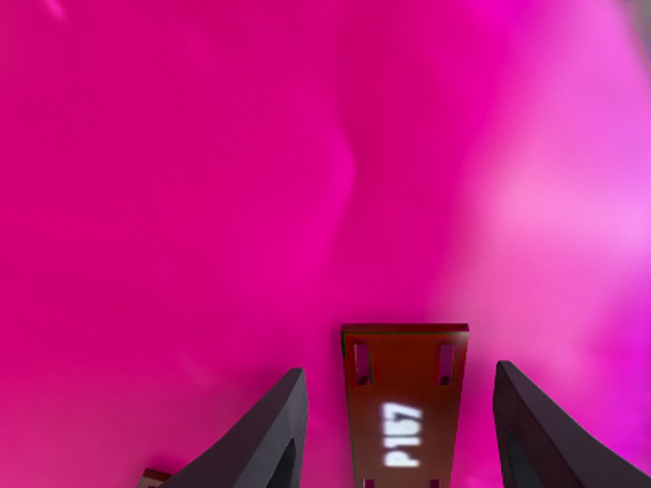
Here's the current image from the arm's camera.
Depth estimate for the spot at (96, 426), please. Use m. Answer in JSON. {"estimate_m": 0.145}
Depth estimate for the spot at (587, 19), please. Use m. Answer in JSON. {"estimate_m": 0.066}
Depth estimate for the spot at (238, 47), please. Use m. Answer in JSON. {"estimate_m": 0.076}
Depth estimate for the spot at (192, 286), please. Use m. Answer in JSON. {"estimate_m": 0.108}
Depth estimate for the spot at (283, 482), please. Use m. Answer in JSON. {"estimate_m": 0.100}
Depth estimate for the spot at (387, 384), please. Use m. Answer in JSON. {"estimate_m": 0.116}
